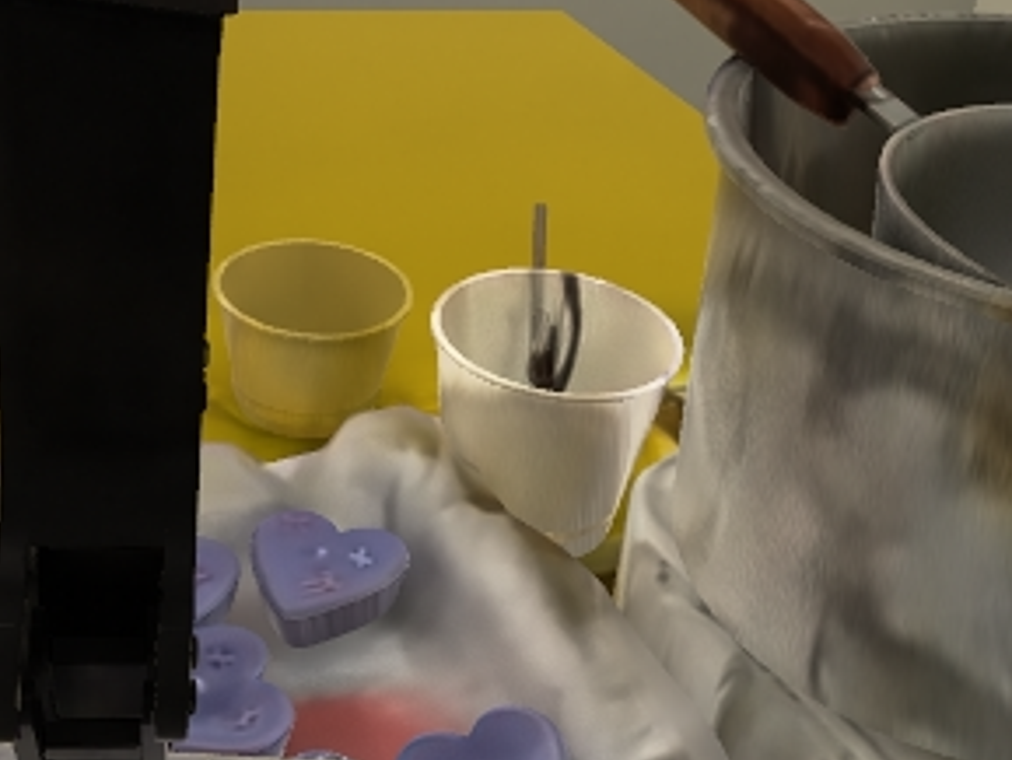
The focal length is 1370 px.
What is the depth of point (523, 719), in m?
0.295
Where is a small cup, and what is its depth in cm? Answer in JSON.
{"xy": [320, 372], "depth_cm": 38.0}
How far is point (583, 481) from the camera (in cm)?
35.1
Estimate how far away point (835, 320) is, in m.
0.226
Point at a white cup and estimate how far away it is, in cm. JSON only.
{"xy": [523, 415], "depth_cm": 33.4}
